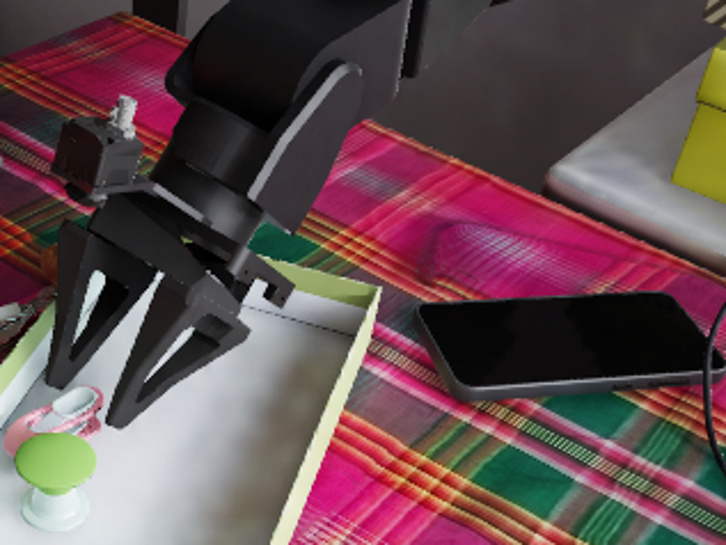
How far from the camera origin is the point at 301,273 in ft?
2.247

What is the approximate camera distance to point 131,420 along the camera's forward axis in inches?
23.25

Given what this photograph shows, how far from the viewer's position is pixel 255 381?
0.653m

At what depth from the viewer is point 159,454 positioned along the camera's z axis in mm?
595

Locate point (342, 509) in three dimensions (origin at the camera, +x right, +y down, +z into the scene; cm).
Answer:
(-1.0, 11.1, 59.0)

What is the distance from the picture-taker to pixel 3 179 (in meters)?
0.776

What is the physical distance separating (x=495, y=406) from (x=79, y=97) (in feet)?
1.266

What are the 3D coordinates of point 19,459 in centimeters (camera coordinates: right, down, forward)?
(-14.7, 8.0, 53.2)

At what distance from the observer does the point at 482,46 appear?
5.786 feet

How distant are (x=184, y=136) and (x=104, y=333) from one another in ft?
0.361

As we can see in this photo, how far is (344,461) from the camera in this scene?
61.8 centimetres

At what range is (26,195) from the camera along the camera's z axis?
0.764m

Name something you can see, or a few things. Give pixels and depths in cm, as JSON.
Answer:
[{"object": "phone", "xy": [585, 353], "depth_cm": 70.9}]
